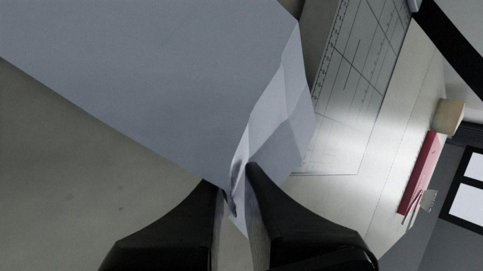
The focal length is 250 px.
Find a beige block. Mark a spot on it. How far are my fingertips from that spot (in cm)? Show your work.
Where the fingertips would meet: at (234, 178), depth ≈ 12.2 cm
Beige block: at (445, 123), depth ≈ 90.7 cm
Ahead = object depth − fingertip depth = 90.7 − 12.2 = 78.5 cm
Right of the fingertips ≈ 75.0 cm
Down from the fingertips ≈ -6.5 cm
Total distance = √(ahead² + right² + down²) = √(78.5² + 75.0² + (-6.5)²) = 108.8 cm
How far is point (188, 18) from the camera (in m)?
0.099
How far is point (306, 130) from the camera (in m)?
0.178
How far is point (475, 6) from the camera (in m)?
0.478
